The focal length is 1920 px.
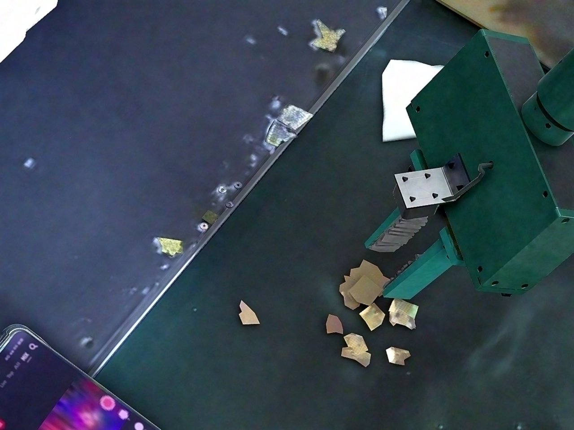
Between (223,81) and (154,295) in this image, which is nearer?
(154,295)

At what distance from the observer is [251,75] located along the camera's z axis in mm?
1431

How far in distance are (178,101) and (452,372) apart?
0.280 meters

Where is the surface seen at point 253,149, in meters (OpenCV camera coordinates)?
(-0.024, -0.047, 1.390)

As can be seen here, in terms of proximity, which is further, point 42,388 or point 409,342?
point 409,342

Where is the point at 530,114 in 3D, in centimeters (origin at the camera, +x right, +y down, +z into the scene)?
(15.5, -6.4, 122.3)

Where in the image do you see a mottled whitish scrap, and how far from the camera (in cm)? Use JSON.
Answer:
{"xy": [296, 114], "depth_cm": 141.5}

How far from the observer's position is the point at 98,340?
1267 millimetres

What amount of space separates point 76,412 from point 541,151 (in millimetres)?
339

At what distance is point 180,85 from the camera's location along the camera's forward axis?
4.628 ft

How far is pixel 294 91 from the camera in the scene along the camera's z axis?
4.697ft

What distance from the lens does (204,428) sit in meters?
1.276

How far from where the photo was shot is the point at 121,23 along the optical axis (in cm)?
143.4

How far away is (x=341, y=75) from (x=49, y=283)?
307 mm

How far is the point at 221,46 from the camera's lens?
1.442 m

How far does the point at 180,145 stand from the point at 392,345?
8.21 inches

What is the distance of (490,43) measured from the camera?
1258 mm

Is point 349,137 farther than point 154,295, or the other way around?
point 349,137

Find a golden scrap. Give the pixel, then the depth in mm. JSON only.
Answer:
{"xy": [372, 310], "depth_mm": 1359}
